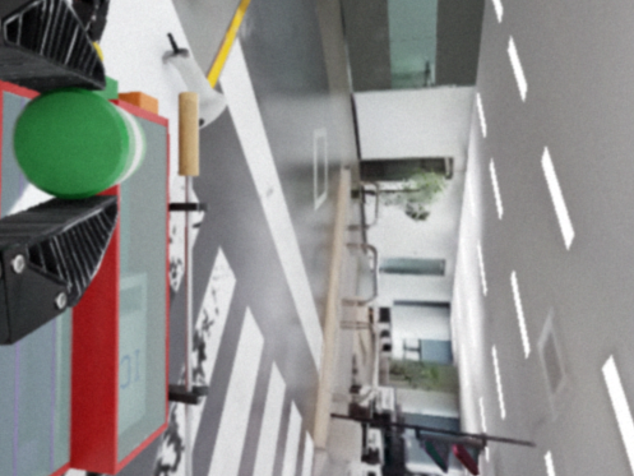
<question>So how far away from us is the scanner at (181, 55) in this picture? Reply in plain English.</question>
<answer>The scanner at (181, 55) is at a depth of 0.797 m.</answer>
<question>How far are the scanner at (181, 55) and the long rod at (193, 144) from each other? Reply in plain English.</question>
<answer>As the crow flies, the scanner at (181, 55) to the long rod at (193, 144) is 0.444 m.</answer>
<question>What is the depth value of the long rod at (193, 144)? Reply in plain English.</question>
<answer>The camera is separated from the long rod at (193, 144) by 0.440 m.</answer>
<question>If I'm looking through this camera, how far away is point (186, 213)? Reply in plain English.</question>
<answer>Seen from the camera, point (186, 213) lies at a depth of 0.447 m.</answer>
<question>Is it the case that point (101, 447) is closer to the camera than point (95, 102)?</question>
<answer>no</answer>
